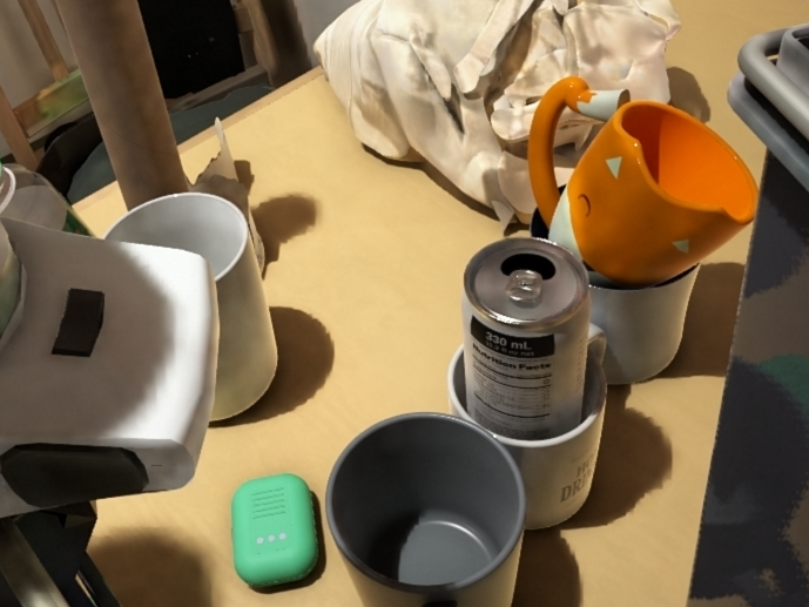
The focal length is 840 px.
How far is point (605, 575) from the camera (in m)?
0.426
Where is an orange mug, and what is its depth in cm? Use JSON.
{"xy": [678, 216], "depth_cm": 40.5}
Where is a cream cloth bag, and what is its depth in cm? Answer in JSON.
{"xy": [478, 28], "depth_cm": 62.1}
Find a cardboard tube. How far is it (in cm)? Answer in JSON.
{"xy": [113, 11], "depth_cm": 47.6}
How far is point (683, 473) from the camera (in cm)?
46.0
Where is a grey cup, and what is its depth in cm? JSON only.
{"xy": [442, 530], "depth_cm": 45.1}
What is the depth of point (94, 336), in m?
0.203
